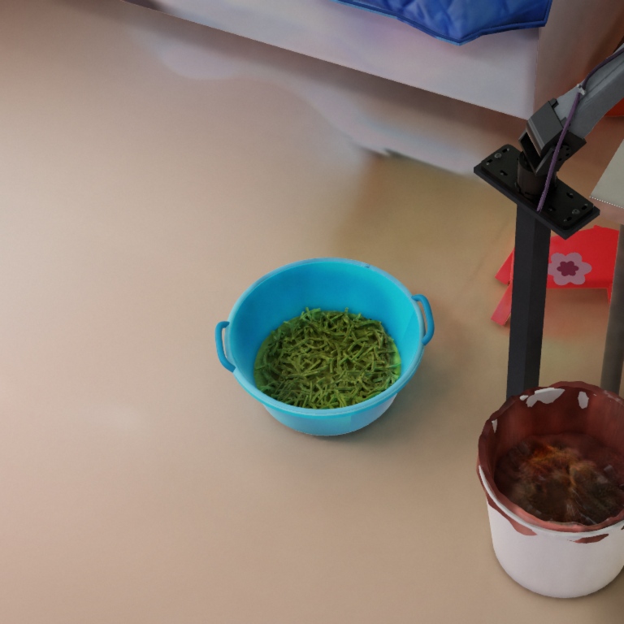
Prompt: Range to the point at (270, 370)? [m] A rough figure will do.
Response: 3.4

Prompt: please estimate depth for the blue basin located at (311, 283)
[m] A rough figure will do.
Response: 3.4

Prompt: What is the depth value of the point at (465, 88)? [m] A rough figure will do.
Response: 3.4

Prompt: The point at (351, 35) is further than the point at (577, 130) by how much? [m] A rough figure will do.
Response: 0.8

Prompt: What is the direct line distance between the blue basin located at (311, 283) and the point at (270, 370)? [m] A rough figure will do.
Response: 0.2

